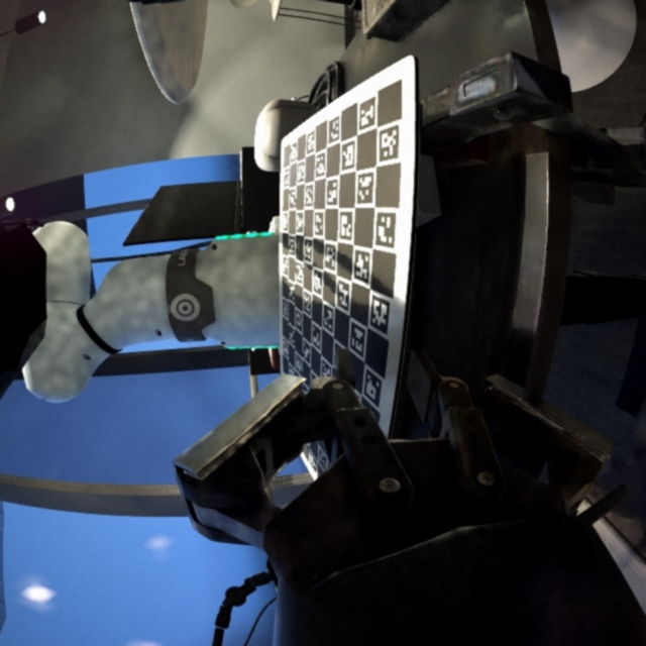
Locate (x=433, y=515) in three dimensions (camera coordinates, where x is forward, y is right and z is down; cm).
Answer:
(6.7, 2.6, 4.6)

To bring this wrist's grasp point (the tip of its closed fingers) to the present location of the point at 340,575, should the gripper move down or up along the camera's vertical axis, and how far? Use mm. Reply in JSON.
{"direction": "down", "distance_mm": 17}

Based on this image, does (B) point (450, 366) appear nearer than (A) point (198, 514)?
No

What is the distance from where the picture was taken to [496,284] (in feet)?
0.469

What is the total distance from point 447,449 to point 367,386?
0.272 ft

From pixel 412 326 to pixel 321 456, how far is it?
0.415 ft

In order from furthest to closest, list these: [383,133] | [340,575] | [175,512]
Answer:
[175,512] > [383,133] > [340,575]

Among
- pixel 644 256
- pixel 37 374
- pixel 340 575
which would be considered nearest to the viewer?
pixel 340 575

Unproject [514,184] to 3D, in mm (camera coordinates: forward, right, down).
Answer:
(121, 85, -62)

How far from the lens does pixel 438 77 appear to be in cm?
15.6

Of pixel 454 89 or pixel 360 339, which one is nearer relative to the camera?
pixel 454 89

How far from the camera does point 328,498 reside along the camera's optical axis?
0.242ft

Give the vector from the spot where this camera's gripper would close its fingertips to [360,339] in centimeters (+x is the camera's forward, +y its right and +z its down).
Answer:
(0.5, -0.9, -1.3)

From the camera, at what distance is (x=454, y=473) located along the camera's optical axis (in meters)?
0.080

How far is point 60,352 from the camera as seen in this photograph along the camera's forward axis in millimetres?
311

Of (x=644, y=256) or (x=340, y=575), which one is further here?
(x=644, y=256)

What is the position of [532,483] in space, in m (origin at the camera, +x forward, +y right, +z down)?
(0.073, 0.060, 0.046)

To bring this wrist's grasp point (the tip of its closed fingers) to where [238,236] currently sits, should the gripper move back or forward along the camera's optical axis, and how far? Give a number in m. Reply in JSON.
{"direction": "forward", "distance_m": 0.206}

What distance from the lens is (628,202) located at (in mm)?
548

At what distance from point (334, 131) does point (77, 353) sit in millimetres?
374

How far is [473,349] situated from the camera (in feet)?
0.537

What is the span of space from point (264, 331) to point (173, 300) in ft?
0.372

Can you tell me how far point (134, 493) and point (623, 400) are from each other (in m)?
1.482

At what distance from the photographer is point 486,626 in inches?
0.92

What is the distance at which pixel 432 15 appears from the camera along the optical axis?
14.0 centimetres

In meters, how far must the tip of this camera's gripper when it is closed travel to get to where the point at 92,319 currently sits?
0.337

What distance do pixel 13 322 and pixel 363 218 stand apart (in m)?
0.160
